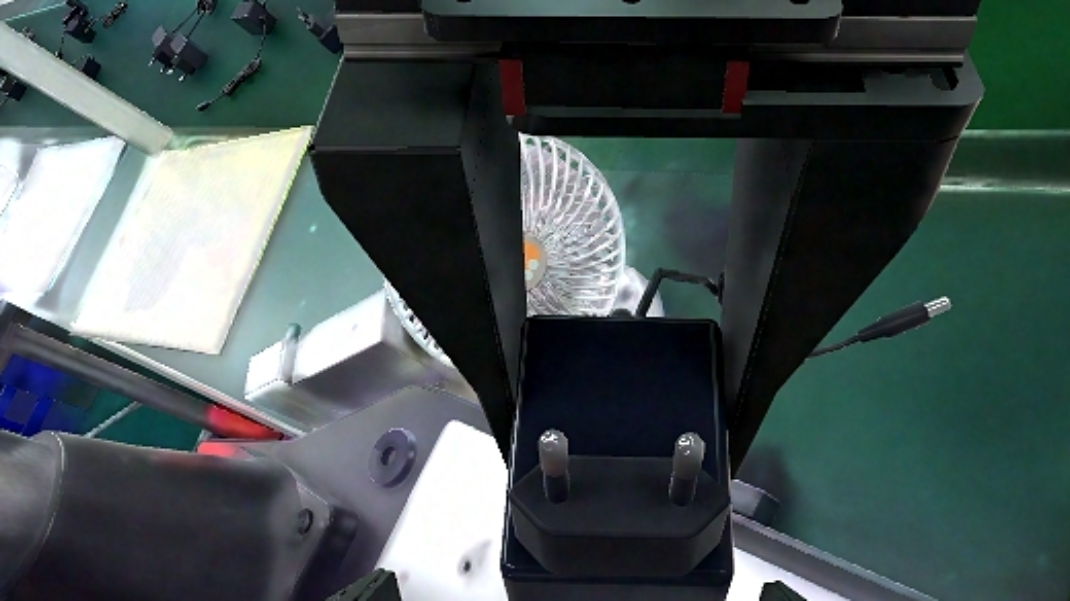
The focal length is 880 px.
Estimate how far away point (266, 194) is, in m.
1.057
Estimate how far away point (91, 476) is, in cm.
52.2
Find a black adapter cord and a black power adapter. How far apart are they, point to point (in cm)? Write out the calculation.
Black adapter cord: at (892, 322), depth ~ 31.6 cm
Black power adapter: at (614, 468), depth ~ 13.5 cm
Offset across the image ~ 10.9 cm
Depth offset = 31.6 - 13.5 = 18.1 cm
Straight-line distance = sqrt(offset across the image**2 + depth offset**2) = sqrt(10.9**2 + 18.1**2) = 21.1 cm
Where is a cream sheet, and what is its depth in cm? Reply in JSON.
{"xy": [210, 200], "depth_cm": 114.6}
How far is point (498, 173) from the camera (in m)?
0.149
